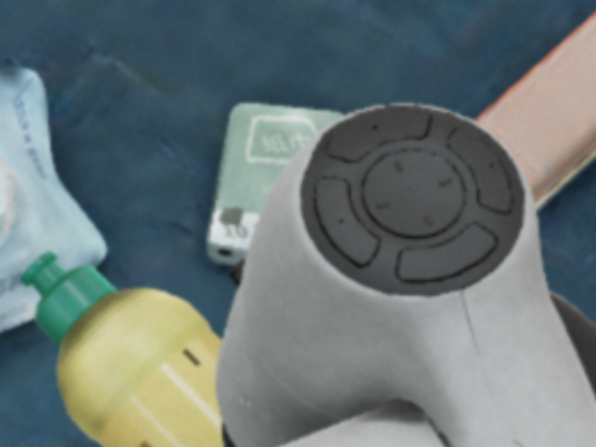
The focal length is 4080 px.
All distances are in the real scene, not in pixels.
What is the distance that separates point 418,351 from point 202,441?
0.298 metres

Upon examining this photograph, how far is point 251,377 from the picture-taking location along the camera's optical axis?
1.342m

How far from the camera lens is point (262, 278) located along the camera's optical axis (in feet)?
4.201

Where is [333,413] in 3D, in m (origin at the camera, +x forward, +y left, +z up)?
(1.307, -0.011, -0.061)

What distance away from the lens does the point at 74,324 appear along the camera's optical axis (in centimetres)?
155.5

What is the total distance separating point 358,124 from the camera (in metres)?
1.261

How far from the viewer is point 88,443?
5.896 feet

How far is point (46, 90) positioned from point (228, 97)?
0.083m

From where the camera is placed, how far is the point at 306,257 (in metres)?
1.242

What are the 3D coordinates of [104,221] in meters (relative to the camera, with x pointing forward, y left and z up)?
(1.847, 0.088, 0.001)

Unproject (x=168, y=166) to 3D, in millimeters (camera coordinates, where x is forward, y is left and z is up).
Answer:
(1861, 59, 26)

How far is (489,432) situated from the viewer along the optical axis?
48.87 inches

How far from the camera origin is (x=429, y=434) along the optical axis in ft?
4.118

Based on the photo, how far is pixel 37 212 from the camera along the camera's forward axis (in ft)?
5.867
